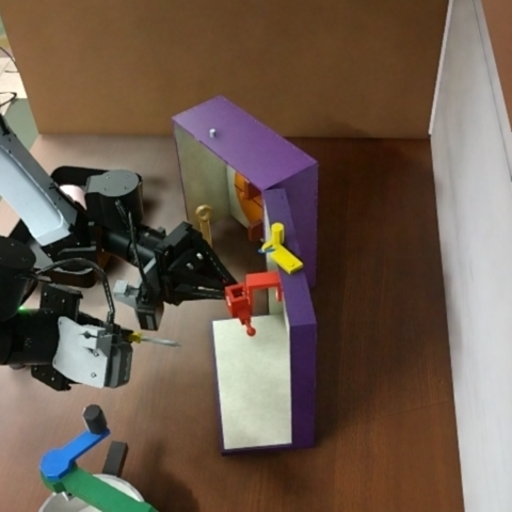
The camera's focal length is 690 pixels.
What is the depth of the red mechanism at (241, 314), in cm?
84.9
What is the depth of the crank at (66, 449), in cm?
65.7
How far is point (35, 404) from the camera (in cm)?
98.8
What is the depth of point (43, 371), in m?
0.72
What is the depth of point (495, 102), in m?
0.77
